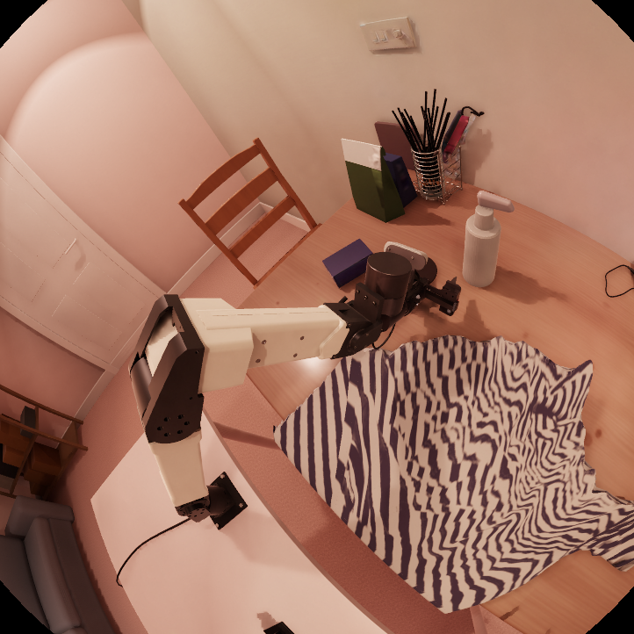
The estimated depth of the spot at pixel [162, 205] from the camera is 68.3 inches.
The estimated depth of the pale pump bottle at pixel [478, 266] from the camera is 18.5 inches.
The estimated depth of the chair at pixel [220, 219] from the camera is 41.2 inches.
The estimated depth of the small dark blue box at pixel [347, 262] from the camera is 24.4 inches.
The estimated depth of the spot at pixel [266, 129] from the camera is 47.3 inches.
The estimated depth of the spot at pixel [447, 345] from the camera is 18.7 inches.
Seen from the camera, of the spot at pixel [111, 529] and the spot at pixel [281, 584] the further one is the spot at pixel [111, 529].
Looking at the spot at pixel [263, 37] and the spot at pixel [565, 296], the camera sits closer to the spot at pixel [565, 296].
